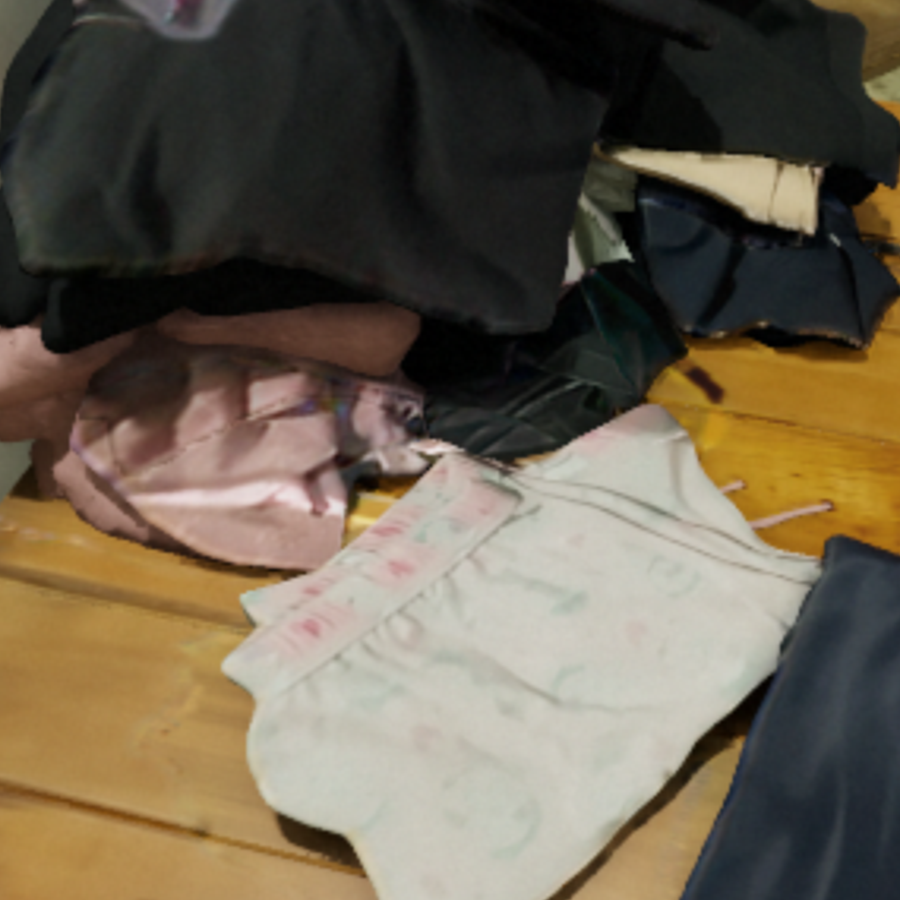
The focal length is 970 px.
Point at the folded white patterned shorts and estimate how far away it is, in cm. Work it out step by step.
Location: (487, 630)
Endpoints: (310, 825), (701, 464)
Span in the image = sqrt((701 - 310)**2 + (825 - 464)**2) = 532 px
Real span ~ 26.1 cm
Distance = focal length * real span / span in the image = 970 * 26.1 / 532 = 47.6 cm
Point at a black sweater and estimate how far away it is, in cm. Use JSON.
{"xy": [285, 26], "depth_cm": 41.3}
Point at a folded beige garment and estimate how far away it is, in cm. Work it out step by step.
Location: (753, 187)
Endpoints: (610, 162), (817, 201)
Span in the image = sqrt((817 - 610)**2 + (201 - 162)**2) = 211 px
Real span ~ 12.8 cm
Distance = focal length * real span / span in the image = 970 * 12.8 / 211 = 58.8 cm
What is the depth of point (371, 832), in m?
0.38
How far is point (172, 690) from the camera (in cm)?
45.1
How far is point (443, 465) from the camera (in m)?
0.50
